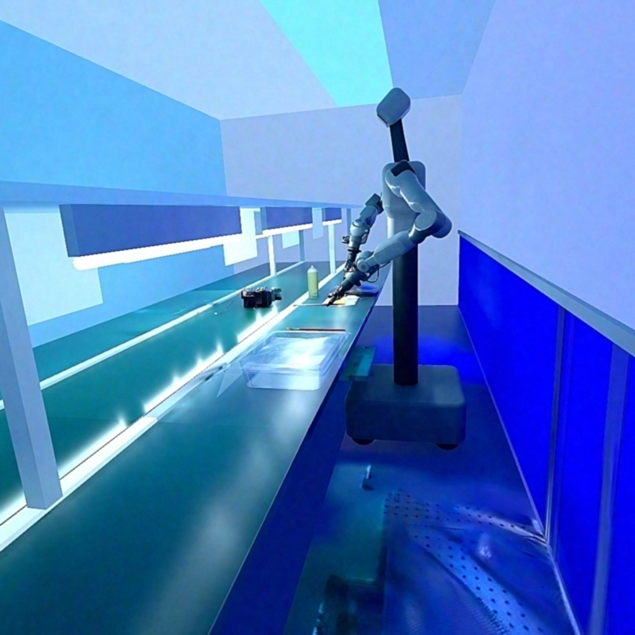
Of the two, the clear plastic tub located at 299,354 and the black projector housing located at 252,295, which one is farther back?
The black projector housing

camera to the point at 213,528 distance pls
0.74 meters

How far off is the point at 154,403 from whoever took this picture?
1.27 meters

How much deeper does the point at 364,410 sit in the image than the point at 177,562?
1.51 meters

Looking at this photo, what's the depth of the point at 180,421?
1.14 meters

